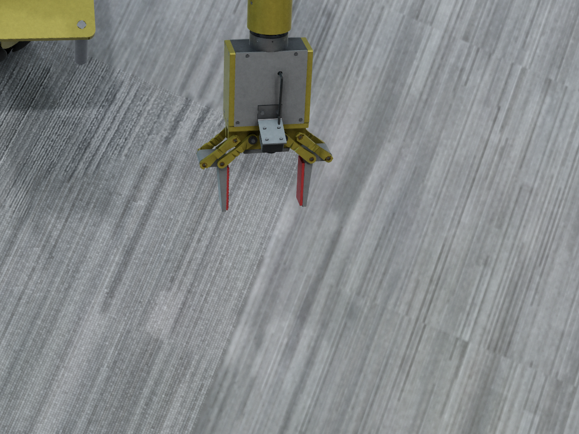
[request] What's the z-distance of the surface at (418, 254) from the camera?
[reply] About 2.0 m
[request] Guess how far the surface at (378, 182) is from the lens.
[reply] About 2.0 m
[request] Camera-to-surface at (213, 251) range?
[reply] About 2.0 m
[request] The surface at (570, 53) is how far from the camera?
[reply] About 2.2 m
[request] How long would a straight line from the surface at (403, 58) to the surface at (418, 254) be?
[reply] About 0.3 m
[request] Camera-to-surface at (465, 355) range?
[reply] About 2.0 m
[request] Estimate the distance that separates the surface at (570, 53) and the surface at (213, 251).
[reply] About 0.7 m
